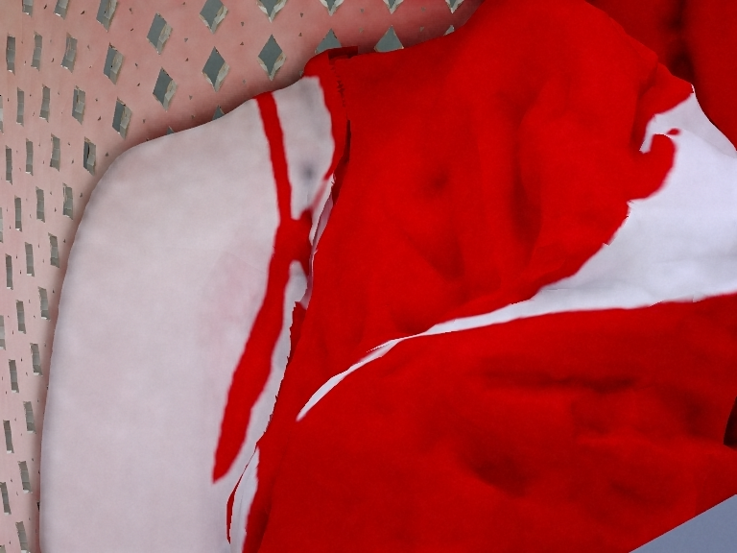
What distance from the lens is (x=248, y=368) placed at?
57.8cm

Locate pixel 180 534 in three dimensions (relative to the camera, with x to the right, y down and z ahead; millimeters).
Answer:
(-34, 47, 552)

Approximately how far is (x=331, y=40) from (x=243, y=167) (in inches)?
2.69

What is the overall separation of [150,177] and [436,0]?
0.068 metres

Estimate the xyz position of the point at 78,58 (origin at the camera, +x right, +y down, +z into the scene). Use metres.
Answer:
(-0.055, -0.041, 0.569)

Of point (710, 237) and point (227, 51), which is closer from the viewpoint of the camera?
point (710, 237)

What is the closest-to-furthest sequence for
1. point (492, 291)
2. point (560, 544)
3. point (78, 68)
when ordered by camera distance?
point (560, 544), point (492, 291), point (78, 68)

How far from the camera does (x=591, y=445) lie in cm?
49.8

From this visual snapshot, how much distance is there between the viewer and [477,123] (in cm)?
56.2

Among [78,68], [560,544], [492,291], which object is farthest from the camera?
[78,68]

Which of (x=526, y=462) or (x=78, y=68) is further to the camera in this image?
(x=78, y=68)

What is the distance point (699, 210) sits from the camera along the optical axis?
20.35 inches

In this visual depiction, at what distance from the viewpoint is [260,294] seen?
59.0 centimetres

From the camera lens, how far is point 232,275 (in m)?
0.586

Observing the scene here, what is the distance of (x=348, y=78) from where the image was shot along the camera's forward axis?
0.601 m

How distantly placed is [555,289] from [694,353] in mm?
26

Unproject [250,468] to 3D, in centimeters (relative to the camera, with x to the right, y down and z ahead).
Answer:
(-2.1, 3.4, 53.0)

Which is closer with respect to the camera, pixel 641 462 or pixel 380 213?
pixel 641 462

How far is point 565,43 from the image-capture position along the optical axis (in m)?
0.549

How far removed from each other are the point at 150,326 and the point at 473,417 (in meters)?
0.097

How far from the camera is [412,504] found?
0.492 metres

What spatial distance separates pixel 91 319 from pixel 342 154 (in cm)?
6.0

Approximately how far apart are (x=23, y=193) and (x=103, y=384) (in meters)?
0.043
